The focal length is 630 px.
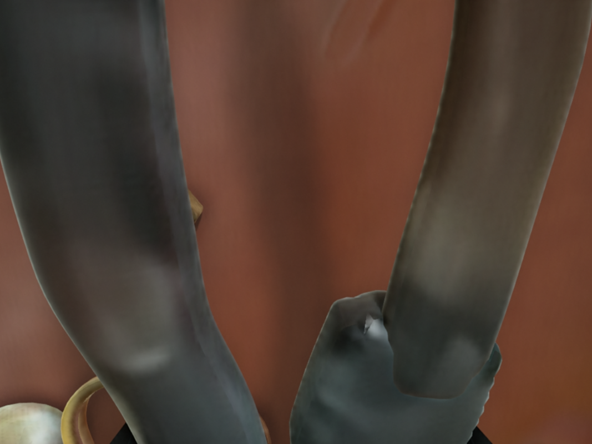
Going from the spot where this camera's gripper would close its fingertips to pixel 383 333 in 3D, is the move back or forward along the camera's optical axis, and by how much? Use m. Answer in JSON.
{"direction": "back", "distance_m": 0.017}

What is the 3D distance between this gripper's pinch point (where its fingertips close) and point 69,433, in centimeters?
6.7

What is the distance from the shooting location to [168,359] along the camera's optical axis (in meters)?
0.071

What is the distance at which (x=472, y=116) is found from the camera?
0.210ft

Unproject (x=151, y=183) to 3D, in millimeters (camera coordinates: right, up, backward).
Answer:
(-15, 4, -63)

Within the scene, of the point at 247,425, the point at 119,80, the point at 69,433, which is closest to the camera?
the point at 119,80

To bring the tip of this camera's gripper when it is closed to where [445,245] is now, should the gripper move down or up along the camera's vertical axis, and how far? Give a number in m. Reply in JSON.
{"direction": "up", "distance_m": 0.027}

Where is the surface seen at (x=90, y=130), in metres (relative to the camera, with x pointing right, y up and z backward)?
(-0.020, 0.009, -0.059)

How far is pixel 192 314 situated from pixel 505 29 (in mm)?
44

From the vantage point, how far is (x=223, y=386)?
0.076m

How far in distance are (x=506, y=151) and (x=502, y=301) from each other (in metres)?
0.018

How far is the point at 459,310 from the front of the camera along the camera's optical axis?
7.2cm

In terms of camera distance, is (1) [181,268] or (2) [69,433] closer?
(1) [181,268]

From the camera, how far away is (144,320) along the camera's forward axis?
0.223ft

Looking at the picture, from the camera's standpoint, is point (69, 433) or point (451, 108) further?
point (69, 433)

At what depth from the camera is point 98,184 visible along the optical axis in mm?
61

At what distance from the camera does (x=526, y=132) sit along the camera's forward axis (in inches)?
2.56

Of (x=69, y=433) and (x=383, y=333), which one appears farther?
(x=69, y=433)

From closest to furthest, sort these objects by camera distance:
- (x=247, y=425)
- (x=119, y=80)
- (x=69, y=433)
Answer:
(x=119, y=80)
(x=247, y=425)
(x=69, y=433)

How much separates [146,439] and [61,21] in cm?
4.9

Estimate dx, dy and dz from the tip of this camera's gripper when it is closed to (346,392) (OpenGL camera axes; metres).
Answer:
(0.006, 0.008, 0.015)

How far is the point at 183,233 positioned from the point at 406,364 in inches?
1.21

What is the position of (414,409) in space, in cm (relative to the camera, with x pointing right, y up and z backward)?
(1.5, -2.3, -7.8)

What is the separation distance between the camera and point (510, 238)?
7.0 cm

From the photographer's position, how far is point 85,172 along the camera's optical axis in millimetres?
60
